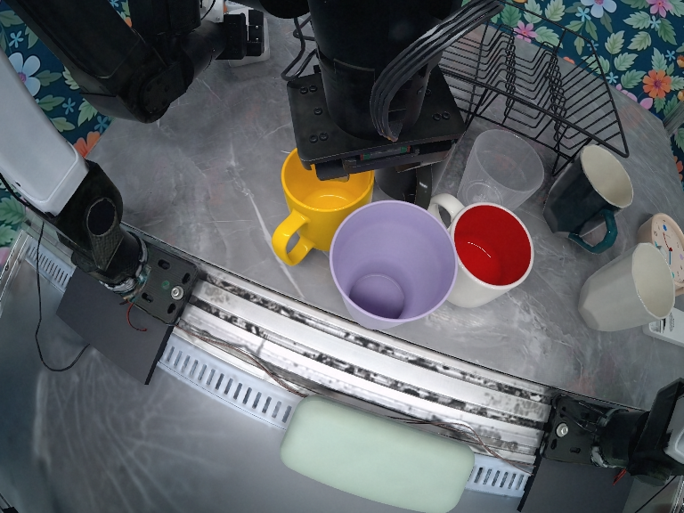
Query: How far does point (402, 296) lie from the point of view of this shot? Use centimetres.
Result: 33 cm
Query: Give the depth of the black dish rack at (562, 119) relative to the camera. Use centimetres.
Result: 28 cm
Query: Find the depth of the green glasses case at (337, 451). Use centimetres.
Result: 23 cm
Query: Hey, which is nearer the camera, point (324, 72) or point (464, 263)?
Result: Point (324, 72)
